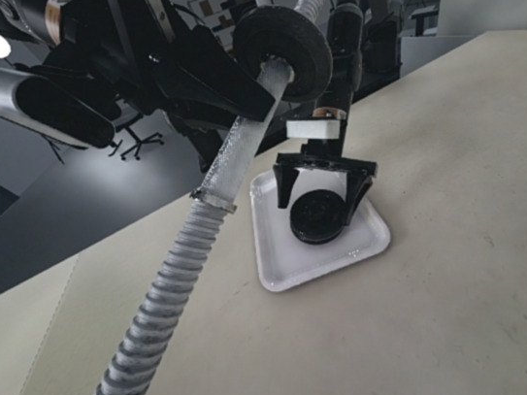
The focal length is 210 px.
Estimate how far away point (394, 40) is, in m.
0.605
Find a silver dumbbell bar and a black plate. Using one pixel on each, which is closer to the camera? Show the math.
Silver dumbbell bar: at (159, 303), depth ≈ 11.6 cm
Black plate: at (295, 26), depth ≈ 14.8 cm
Compare the depths: 11.6 < 14.8
Closer: silver dumbbell bar
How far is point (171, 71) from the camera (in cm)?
13.2
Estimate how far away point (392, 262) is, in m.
0.275
